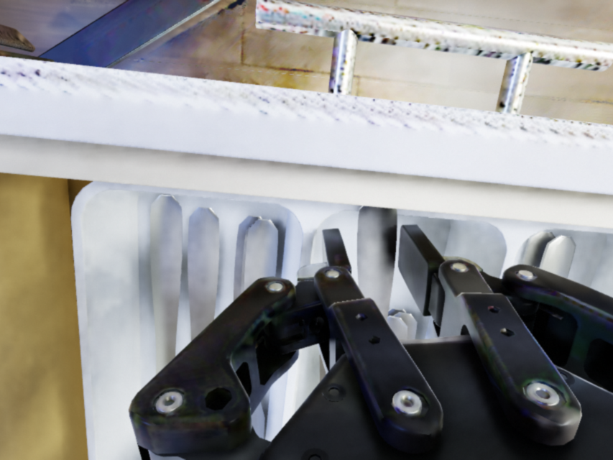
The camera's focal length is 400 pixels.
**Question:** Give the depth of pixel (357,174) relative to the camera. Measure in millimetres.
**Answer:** 132 millimetres.

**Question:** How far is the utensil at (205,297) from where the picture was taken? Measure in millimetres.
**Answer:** 229 millimetres.

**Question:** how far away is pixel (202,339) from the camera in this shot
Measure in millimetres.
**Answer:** 98 millimetres.

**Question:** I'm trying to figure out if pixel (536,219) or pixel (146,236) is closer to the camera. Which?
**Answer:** Pixel (536,219).

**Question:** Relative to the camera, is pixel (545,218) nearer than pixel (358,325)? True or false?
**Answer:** False.

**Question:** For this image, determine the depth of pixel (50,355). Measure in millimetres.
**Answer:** 210 millimetres.

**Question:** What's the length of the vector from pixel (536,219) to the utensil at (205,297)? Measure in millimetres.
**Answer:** 170 millimetres.

